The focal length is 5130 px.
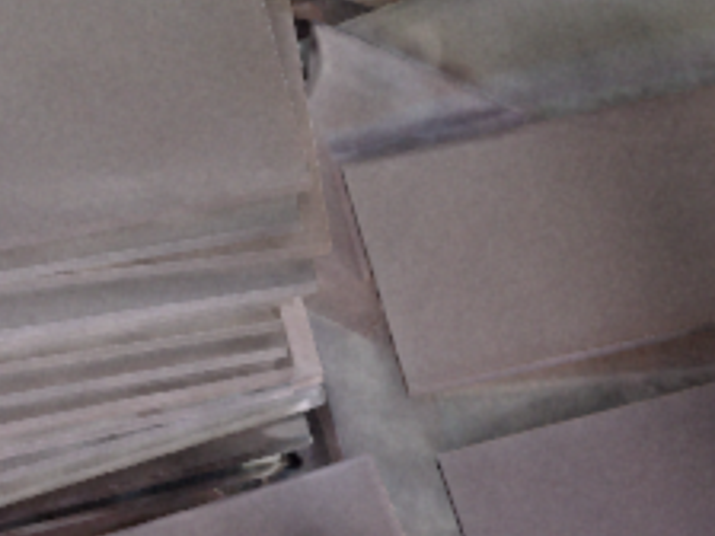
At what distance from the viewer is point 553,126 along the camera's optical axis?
241.4 cm

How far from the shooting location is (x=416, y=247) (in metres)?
2.381

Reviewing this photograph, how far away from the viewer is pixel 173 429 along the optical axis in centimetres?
227.8

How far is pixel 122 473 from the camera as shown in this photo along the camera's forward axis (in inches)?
91.06

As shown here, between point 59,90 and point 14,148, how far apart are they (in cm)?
3.3

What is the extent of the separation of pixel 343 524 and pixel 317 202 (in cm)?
17.5

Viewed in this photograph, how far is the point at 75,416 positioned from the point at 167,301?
8.5 cm

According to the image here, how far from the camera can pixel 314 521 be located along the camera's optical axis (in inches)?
88.90

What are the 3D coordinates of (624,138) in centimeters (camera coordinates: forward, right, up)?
(241.2, 12.5, 6.1)

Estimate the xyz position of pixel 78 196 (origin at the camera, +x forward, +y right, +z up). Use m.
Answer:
(2.131, -0.116, 0.030)

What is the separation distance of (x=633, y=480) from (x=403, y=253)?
0.155m

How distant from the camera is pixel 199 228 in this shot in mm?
2136

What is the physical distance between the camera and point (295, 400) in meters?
2.291

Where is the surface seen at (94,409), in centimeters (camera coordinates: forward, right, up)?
(219.5, -11.3, -6.1)

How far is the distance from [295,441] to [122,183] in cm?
23.2

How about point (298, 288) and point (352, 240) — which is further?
point (352, 240)

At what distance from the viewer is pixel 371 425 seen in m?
2.347

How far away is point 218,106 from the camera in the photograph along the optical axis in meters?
2.153

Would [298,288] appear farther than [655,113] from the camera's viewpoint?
No

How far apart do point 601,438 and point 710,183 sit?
0.144 m
